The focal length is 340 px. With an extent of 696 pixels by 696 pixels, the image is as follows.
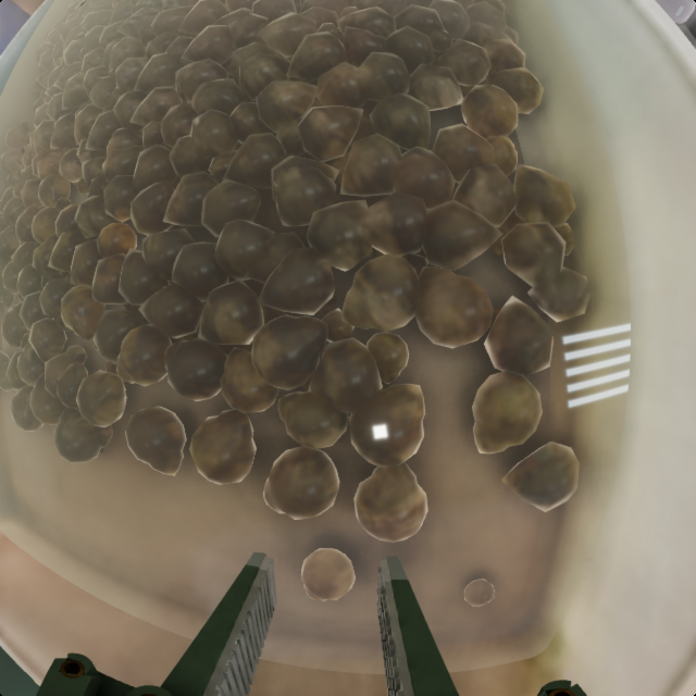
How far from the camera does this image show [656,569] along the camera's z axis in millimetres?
49

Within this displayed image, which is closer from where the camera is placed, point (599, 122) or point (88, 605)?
point (599, 122)

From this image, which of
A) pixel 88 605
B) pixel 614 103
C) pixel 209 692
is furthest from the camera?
pixel 88 605

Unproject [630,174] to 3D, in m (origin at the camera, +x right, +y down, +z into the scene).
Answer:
(0.084, -0.052, 0.066)

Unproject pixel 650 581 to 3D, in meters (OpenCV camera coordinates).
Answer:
(0.083, 0.064, 0.049)

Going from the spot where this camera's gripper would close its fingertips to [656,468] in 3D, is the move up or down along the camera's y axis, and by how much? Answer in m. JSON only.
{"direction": "up", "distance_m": 0.054}

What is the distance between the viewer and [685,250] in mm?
51

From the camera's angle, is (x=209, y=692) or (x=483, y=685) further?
(x=483, y=685)

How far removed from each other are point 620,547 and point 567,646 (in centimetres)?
5.5

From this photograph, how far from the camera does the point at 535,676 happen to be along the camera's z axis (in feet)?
0.244

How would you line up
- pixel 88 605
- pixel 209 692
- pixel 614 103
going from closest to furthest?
1. pixel 209 692
2. pixel 614 103
3. pixel 88 605

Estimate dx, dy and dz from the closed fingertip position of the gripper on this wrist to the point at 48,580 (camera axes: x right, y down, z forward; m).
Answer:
(-0.169, 0.050, 0.005)

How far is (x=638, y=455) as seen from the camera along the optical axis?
69 mm

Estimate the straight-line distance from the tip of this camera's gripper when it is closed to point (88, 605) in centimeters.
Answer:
13.9

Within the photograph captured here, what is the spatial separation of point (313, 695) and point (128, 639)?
8.9cm

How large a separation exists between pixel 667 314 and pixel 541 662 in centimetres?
14.2

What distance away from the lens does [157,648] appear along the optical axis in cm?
9.2

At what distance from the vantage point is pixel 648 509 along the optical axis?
0.060 m

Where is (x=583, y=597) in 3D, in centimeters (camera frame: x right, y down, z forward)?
(8.6, 9.1, 7.8)

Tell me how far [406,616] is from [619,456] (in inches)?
3.17

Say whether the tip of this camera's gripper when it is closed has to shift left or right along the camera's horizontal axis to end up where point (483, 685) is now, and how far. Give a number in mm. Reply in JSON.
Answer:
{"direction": "right", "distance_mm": 62}

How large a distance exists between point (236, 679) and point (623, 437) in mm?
128

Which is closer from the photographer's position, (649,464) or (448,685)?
(448,685)

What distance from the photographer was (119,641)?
0.088 metres

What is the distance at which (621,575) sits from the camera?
63mm

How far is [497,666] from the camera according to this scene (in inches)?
3.46
